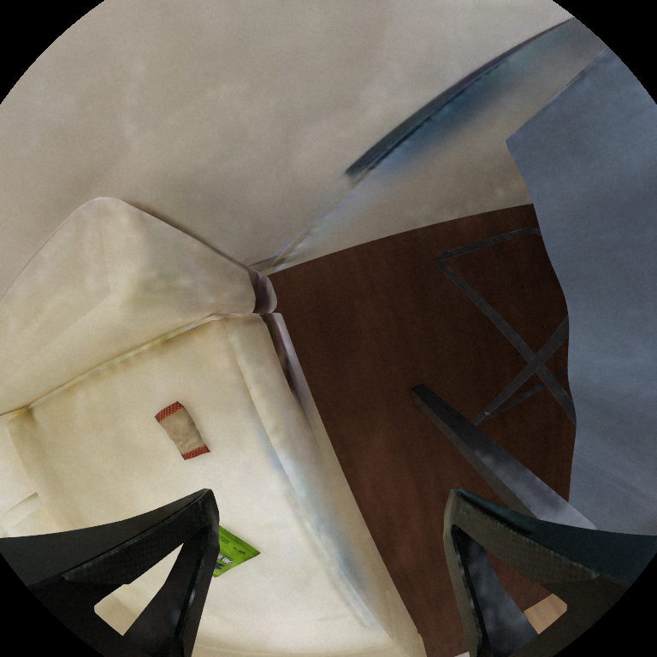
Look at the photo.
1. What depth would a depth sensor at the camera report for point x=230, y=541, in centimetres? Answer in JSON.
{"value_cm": 30.6}
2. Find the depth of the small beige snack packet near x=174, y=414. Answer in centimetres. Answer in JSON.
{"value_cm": 29.2}
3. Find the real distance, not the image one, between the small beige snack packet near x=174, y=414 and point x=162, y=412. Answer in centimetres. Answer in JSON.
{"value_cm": 2.1}
